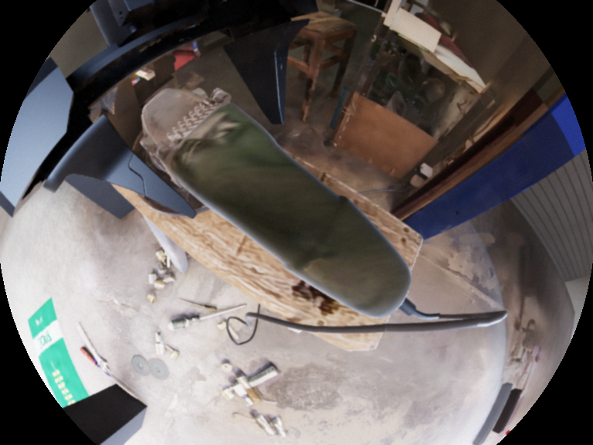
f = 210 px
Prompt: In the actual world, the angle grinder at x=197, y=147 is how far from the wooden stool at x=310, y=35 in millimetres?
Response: 623 mm

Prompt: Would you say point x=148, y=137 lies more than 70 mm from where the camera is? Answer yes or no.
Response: yes

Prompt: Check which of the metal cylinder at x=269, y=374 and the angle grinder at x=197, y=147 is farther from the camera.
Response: the metal cylinder

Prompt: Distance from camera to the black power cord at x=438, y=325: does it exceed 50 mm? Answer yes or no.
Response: yes

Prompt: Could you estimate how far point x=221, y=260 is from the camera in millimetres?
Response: 178 mm

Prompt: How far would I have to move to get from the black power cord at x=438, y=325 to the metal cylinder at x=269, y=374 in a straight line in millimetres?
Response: 557 mm

